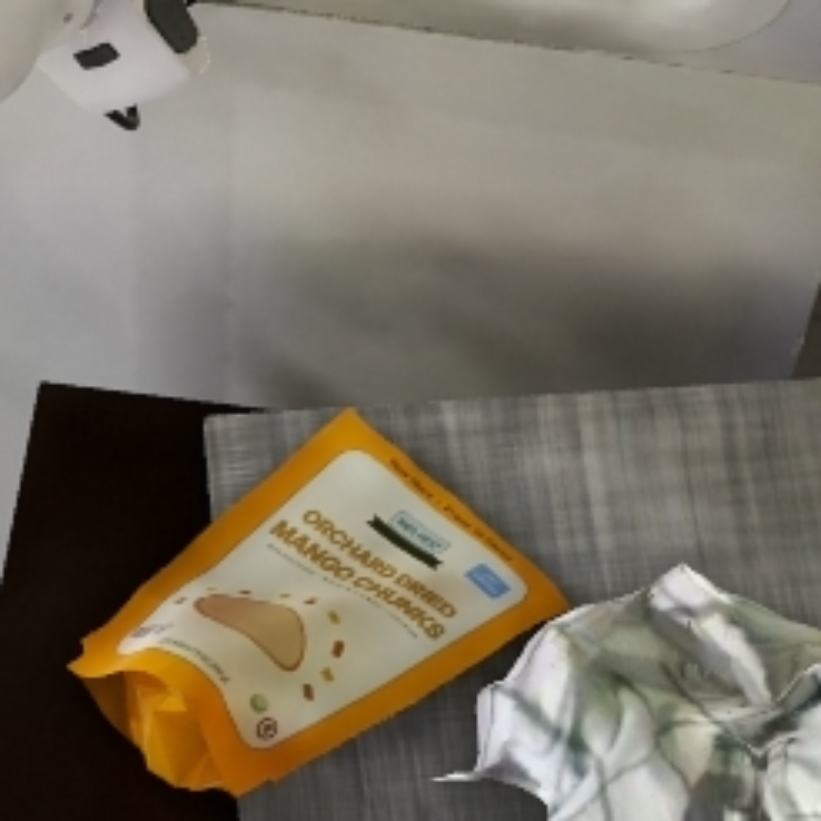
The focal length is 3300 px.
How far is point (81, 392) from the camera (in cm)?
154.1
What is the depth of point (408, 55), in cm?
151.0
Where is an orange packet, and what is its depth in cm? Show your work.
Pixel: (265, 625)
Opposite edges: (152, 770), (463, 504)
Size in the image = sqrt((463 - 152)^2 + (770 - 504)^2) = 409 px
Actual size: about 19.1 cm
Distance = focal length * actual size / size in the image = 3300 * 19.1 / 409 = 154.1 cm
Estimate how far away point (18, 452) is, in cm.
184.8
